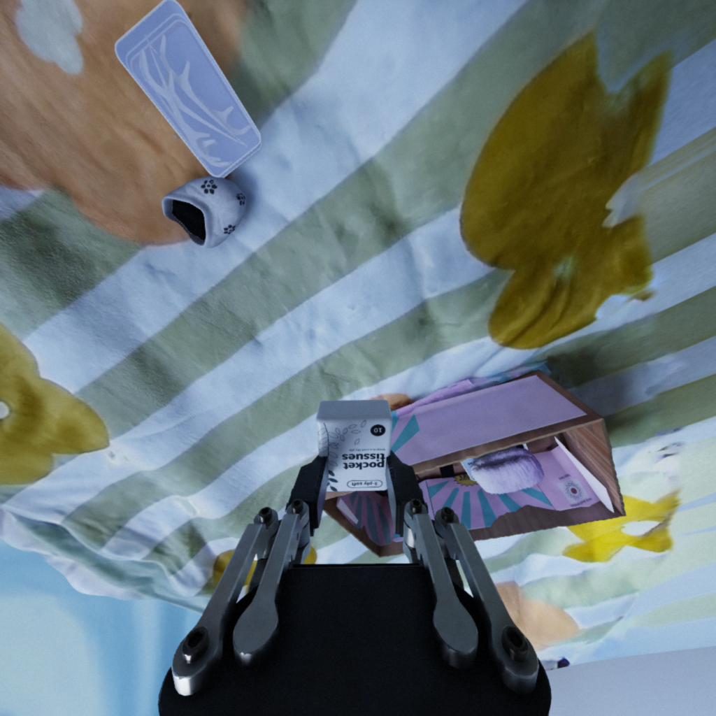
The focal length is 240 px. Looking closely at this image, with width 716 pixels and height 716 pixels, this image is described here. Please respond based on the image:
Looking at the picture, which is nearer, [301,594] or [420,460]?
[301,594]

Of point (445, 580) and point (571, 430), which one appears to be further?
point (571, 430)

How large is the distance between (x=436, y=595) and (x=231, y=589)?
2.36 inches

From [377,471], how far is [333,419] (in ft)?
0.164

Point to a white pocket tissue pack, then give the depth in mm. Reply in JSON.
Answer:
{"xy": [355, 449], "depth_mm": 152}

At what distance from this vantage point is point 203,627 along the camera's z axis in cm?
6.0

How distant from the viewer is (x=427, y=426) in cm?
30.8

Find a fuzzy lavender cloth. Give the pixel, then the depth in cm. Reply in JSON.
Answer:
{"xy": [488, 472], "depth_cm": 31.3}

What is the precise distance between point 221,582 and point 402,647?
0.054m

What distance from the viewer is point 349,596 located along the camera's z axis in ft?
0.246

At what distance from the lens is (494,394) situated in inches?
11.62

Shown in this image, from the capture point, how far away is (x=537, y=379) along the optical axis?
0.282 m

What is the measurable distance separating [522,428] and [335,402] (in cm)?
19.8

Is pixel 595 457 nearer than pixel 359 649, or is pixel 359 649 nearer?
pixel 359 649

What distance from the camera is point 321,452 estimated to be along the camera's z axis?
0.152m

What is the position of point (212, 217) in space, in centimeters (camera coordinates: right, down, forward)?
(-12.9, -12.4, 21.5)

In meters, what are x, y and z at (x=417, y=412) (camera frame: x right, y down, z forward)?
(0.083, 0.076, 0.336)

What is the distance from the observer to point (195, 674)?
0.055 meters

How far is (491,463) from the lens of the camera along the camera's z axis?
32.5cm
